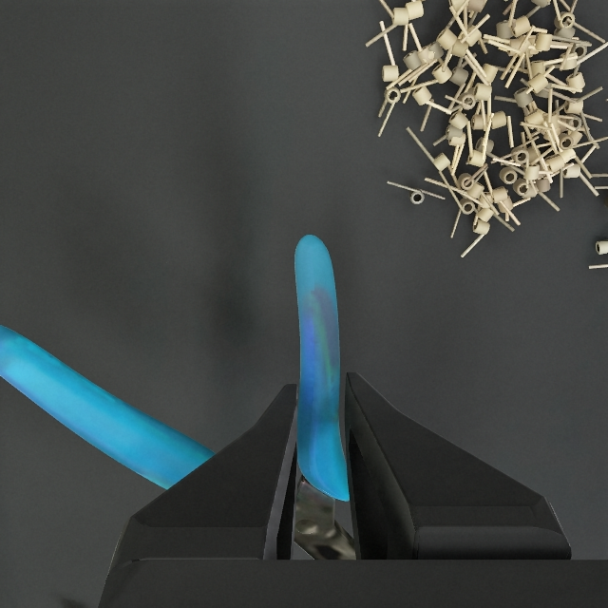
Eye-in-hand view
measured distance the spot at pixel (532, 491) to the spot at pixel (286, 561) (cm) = 3
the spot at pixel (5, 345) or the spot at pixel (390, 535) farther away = spot at pixel (5, 345)
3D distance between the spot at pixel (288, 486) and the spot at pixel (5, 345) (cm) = 7
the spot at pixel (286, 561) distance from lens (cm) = 7
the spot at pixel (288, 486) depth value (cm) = 14
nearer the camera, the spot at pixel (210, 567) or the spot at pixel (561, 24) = spot at pixel (210, 567)
